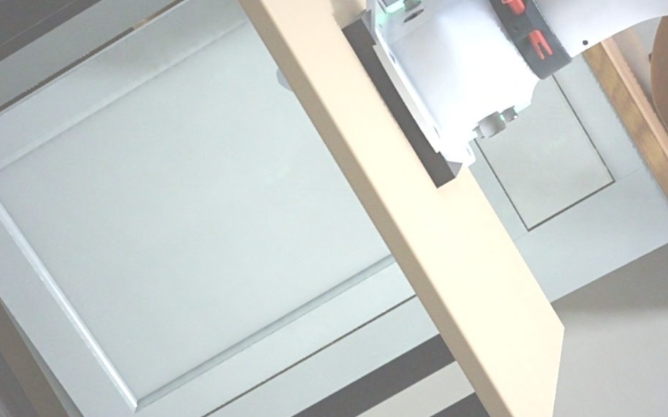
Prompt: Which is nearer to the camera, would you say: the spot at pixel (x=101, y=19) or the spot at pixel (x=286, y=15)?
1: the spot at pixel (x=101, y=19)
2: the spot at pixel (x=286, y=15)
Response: 2

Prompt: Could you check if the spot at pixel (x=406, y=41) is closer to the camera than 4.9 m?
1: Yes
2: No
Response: 1

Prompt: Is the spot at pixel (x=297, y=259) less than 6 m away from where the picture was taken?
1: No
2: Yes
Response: 2

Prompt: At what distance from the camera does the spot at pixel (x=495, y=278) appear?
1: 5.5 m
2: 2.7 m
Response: 2

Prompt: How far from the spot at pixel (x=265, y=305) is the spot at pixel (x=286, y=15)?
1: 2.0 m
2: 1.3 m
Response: 2

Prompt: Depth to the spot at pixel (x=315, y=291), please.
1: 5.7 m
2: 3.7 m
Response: 2

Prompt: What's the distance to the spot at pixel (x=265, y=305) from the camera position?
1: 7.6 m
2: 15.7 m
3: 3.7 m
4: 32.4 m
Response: 3

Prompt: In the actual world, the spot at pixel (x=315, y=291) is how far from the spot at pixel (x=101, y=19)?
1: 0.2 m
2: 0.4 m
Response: 2

